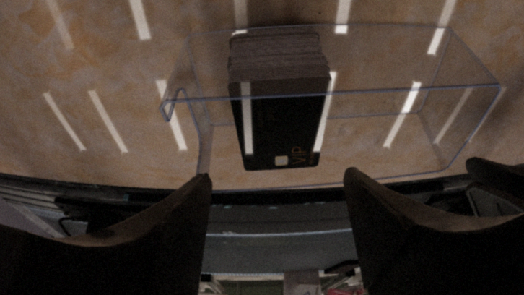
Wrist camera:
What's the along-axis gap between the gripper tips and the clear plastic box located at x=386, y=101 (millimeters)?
84 mm.
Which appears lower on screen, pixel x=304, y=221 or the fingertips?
Pixel x=304, y=221.
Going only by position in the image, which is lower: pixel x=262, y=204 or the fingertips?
Pixel x=262, y=204.
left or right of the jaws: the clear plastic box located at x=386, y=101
Right.
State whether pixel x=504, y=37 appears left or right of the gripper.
Right.
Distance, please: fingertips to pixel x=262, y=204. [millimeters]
239 mm.
